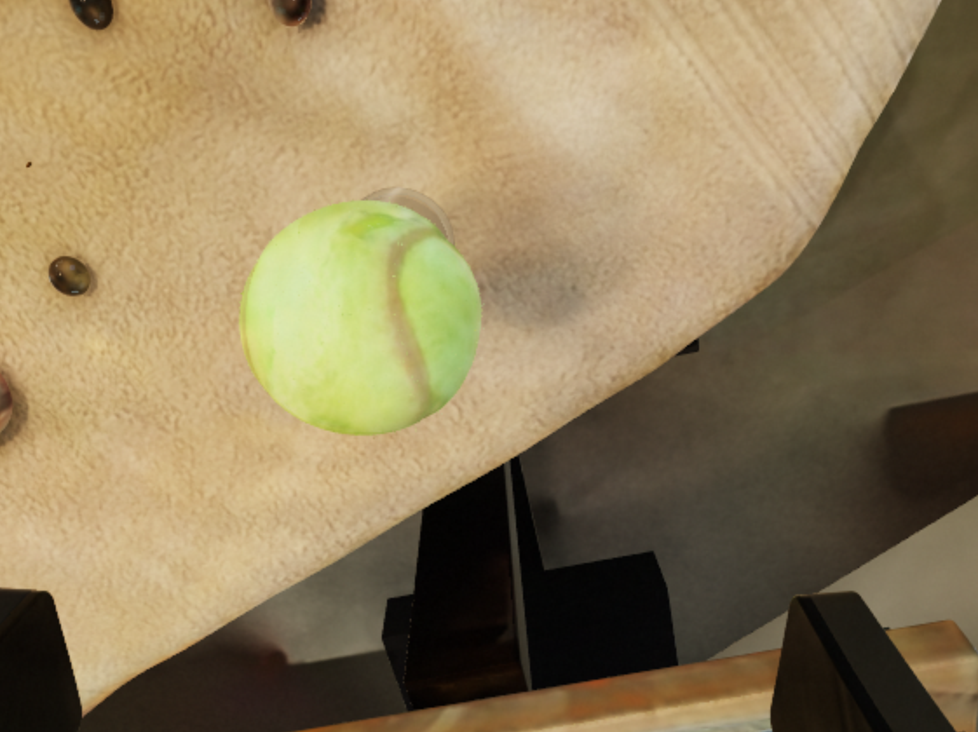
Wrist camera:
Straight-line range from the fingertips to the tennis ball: 8 cm.
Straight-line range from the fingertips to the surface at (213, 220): 21 cm.
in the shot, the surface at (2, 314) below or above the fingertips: Above.
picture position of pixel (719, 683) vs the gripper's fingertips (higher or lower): Lower.
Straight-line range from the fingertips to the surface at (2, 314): 26 cm.
